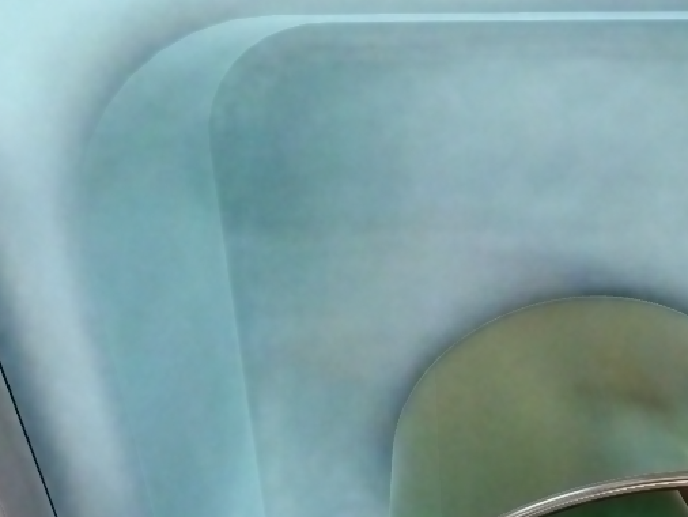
Work out how far the spot at (518, 219) is from the camera's viewpoint. Report lengths in centimeters.
Answer: 13.3 cm.
Say the depth of the spot at (603, 121). Report lengths in centimeters.
Answer: 12.3 cm.
The spot at (166, 242) — depth in centimeters?
Answer: 10.7 cm.
Distance of the spot at (317, 211) from the lens in centimeters?
Answer: 13.7 cm.
Tell me how far into the scene the spot at (154, 350) sits, measured from the camera. Report lengths in centimeters.
Answer: 10.2 cm.
How far does the spot at (386, 34) lie from the point of view of this shot in centimeters?
Answer: 11.9 cm.
Give me the range from the camera to the spot at (518, 389). Report lengths in centimeters.
Answer: 11.1 cm.
